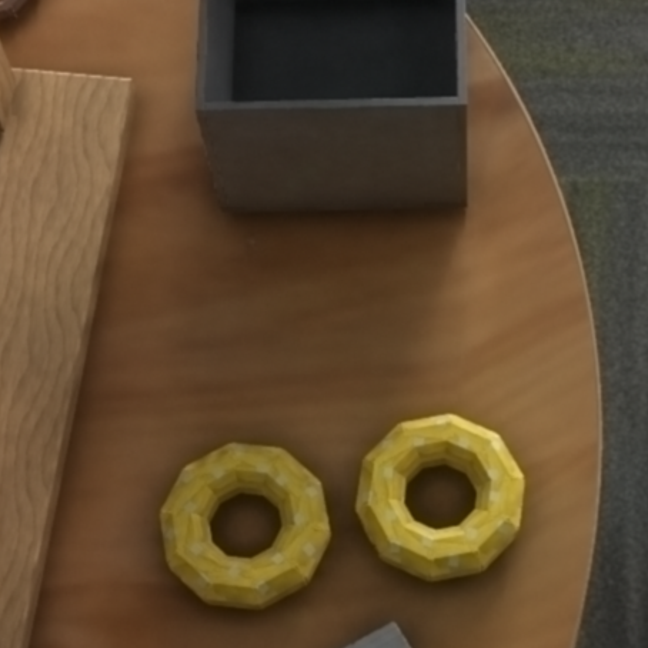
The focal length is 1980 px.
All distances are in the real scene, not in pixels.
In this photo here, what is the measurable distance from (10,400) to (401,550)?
0.469ft

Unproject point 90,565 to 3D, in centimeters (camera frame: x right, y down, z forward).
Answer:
(-7.7, 8.0, 66.1)

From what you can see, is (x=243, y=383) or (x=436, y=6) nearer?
(x=243, y=383)

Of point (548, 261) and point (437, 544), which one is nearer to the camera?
point (437, 544)

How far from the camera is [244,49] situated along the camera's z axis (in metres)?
0.731

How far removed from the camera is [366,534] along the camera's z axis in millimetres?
659

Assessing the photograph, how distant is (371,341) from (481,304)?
4.1 cm

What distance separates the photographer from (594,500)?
2.159 feet

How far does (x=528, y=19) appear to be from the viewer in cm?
162.4

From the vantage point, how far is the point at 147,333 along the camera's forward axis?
0.693m

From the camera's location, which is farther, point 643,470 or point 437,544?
point 643,470

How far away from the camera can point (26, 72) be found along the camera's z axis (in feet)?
2.375

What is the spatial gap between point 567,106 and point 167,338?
0.950m

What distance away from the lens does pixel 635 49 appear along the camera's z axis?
1606 mm

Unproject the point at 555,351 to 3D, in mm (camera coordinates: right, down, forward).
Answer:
(80, 10, 680)

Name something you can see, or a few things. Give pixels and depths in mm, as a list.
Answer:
- yellow spotted ring (269,470): 654 mm

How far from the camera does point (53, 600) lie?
2.158ft
